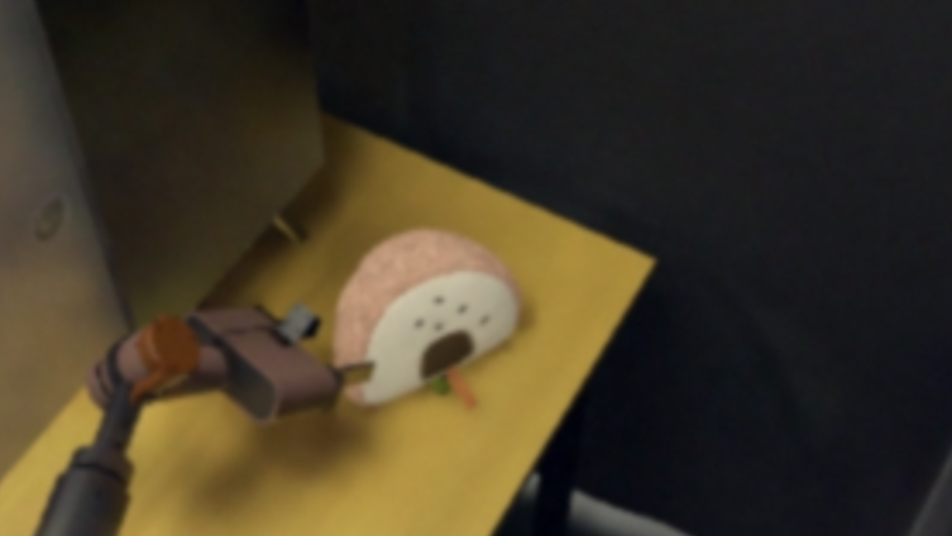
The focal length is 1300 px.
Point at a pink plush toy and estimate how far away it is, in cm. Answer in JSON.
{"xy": [462, 297], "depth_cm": 139.5}
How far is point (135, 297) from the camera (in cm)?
125.8
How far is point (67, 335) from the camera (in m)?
1.224
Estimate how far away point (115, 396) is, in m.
1.076
